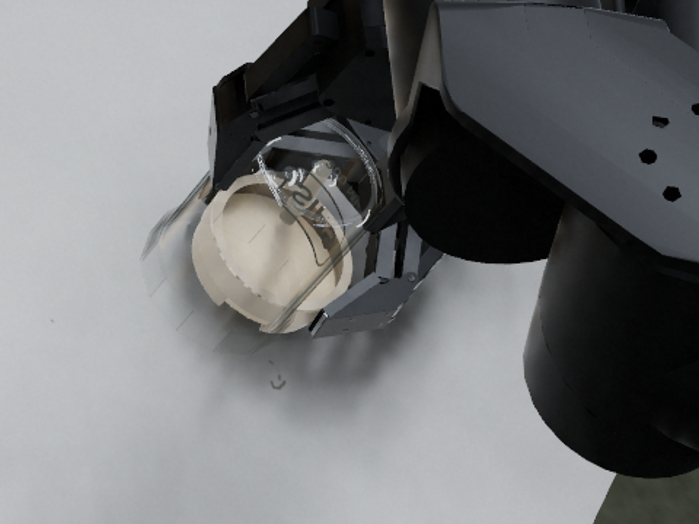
The clear cup at (326, 184) lies at roughly 1.30 m from the camera.
The spot at (517, 38) appears at a camera distance of 0.93 m.
The depth of the spot at (404, 274) is 1.53 m.
